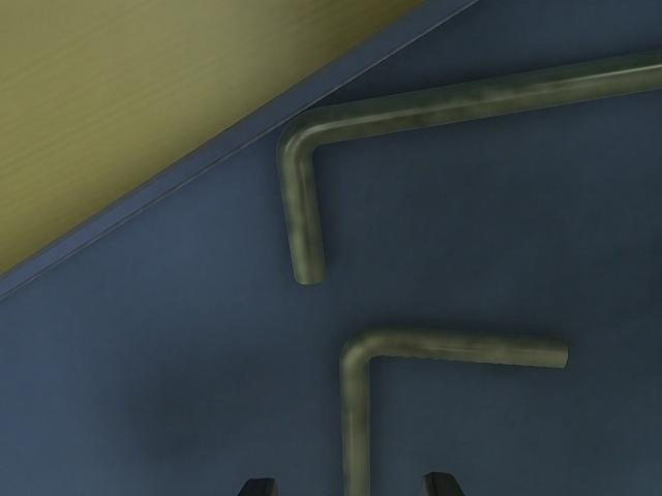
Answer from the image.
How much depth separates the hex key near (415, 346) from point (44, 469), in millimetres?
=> Around 25 mm deeper.
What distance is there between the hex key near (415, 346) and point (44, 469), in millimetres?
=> Estimated: 85 mm.
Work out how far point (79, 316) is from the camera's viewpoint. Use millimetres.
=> I'd say 100 mm.
